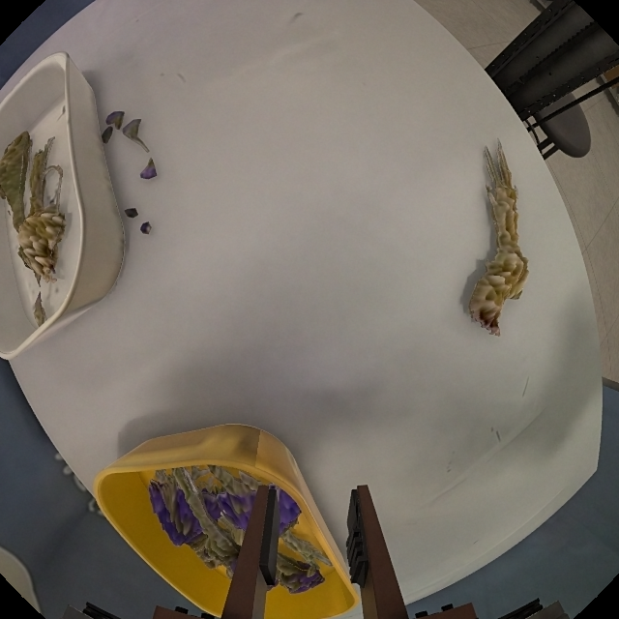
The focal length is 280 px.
> fingertips to the spot at (524, 269), full move in tool frame pls
(A) 14.7 cm right, 9.3 cm up, 8.2 cm forward
(B) 14.7 cm left, 9.3 cm down, 8.2 cm forward
(C) 14.7 cm right, 9.3 cm down, 8.2 cm forward
(D) 14.7 cm left, 9.3 cm up, 8.2 cm forward
A
> Aligning with the spot at (267, 594). Lateral correction? Vertical correction?
(A) 4.8 cm right, 24.6 cm up
(B) 4.8 cm right, 24.6 cm down
(C) 4.8 cm left, 24.6 cm up
(D) 4.8 cm left, 24.6 cm down
D
> need to line the fingers up with the spot at (146, 572), which way, left or right?
(A) right
(B) left
B
> How far is the spot at (146, 572) from me, looking through this camera?
(A) 39.2 cm
(B) 81.5 cm
(C) 18.8 cm
(D) 9.0 cm
C
> Give the up/down error between the gripper's forward axis and the spot at (146, 572), measured in the wrist camera view.
(A) 24.8 cm up
(B) 24.8 cm down
B
